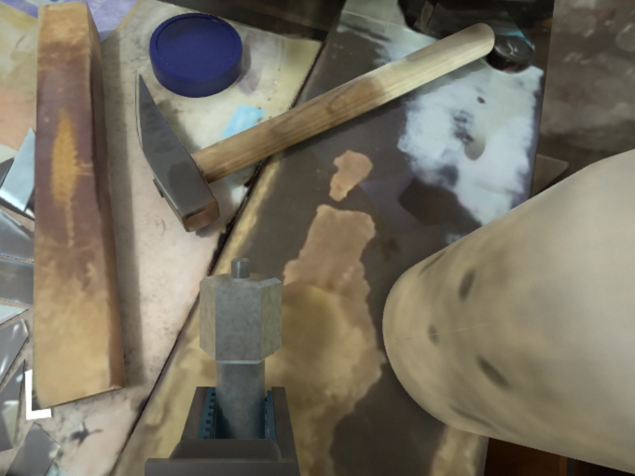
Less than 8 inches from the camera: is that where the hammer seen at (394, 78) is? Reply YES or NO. NO
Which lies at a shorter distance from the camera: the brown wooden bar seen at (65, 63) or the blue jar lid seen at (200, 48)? brown wooden bar
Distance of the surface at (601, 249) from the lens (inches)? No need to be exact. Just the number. 4
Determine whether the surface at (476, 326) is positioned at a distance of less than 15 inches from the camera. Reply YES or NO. YES
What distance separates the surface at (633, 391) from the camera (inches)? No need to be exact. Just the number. 4
